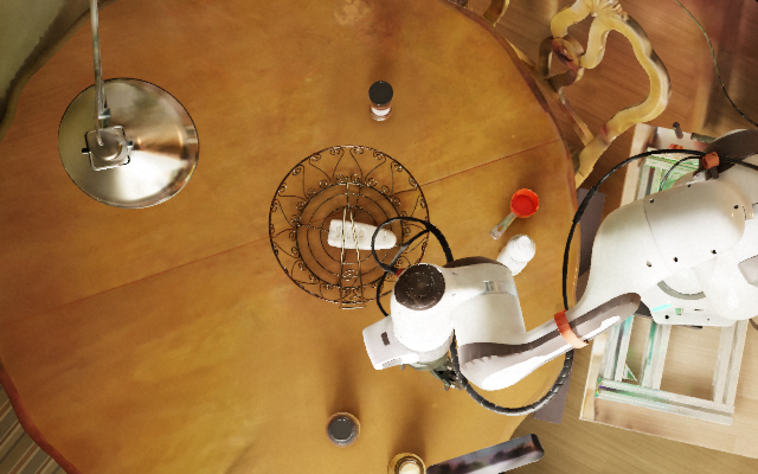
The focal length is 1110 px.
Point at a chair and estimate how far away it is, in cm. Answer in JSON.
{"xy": [592, 149], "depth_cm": 247.1}
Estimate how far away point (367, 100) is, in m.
2.240
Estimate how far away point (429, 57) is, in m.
2.259
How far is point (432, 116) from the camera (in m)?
2.236
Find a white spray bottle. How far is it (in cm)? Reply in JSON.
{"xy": [513, 252], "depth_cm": 201.1}
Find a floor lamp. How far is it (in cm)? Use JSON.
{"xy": [126, 135], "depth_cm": 157.5}
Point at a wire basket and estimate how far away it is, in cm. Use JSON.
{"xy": [357, 183], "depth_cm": 219.3}
